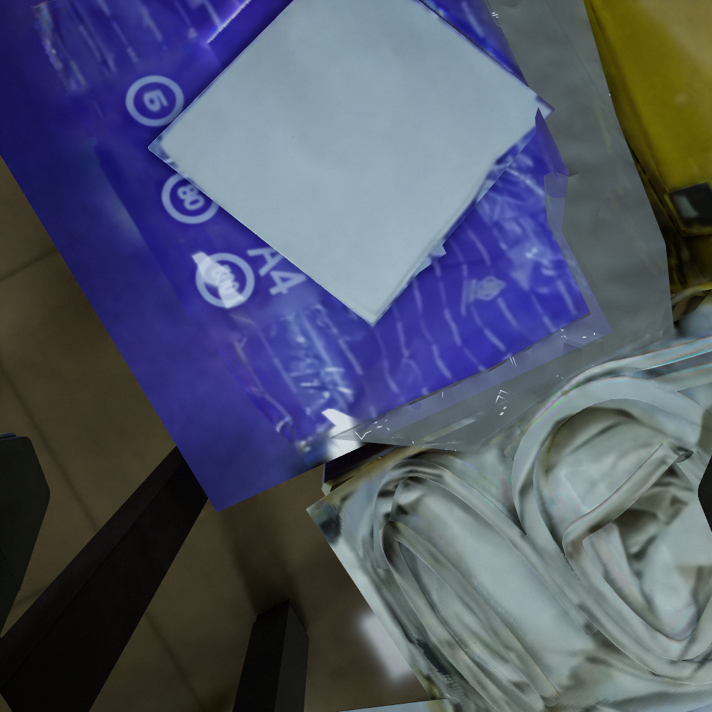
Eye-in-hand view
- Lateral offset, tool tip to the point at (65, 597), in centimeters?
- 14.8 cm to the left
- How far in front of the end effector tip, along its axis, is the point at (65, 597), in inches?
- 6.5 in
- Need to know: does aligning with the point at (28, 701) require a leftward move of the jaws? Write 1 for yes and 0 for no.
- 1
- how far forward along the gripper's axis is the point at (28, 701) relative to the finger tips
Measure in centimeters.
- 8.8 cm
